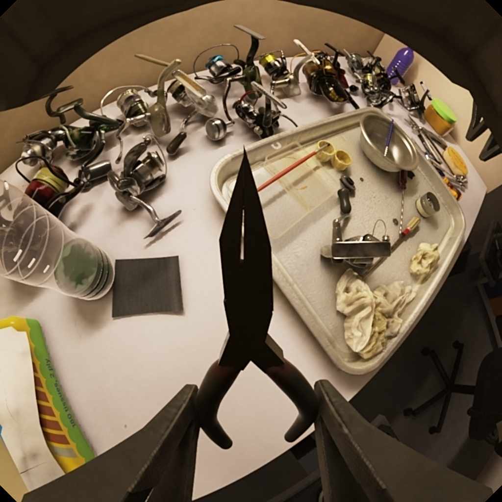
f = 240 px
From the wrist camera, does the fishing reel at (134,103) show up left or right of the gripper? Left, that's it.
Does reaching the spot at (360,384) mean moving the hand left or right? Right, as far as I can tell.
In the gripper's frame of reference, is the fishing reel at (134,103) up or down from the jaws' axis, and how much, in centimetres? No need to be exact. The up/down offset of the fishing reel at (134,103) from the tool axis, in the end effector's frame, is 20cm up.
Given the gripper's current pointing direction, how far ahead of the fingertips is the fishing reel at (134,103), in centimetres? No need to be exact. Around 26cm forward.
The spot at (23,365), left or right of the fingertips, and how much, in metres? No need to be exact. Roughly 0.23m to the left for the spot at (23,365).
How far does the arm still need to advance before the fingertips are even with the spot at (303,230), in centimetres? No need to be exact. The spot at (303,230): 23cm.
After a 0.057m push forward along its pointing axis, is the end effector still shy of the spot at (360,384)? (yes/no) yes
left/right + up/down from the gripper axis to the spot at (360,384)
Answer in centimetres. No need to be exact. The alignment correction needed for the spot at (360,384) in the tool frame is 14cm to the right and 16cm down.
